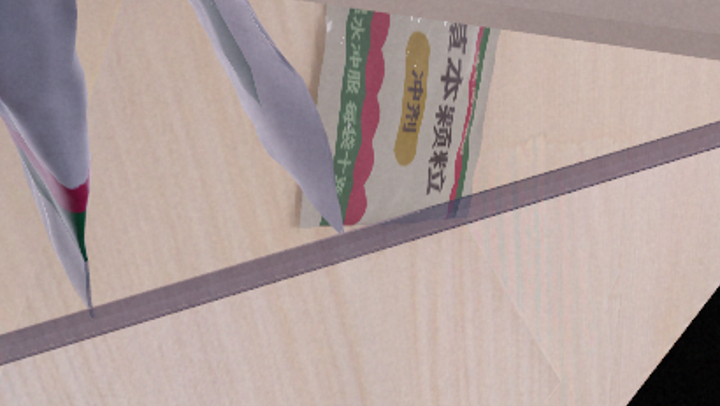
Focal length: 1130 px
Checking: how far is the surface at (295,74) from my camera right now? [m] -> 0.065 m
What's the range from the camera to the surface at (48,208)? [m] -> 0.084 m
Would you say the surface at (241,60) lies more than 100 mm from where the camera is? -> no
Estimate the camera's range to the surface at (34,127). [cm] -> 7.1 cm
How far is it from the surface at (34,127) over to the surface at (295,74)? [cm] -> 1.8 cm
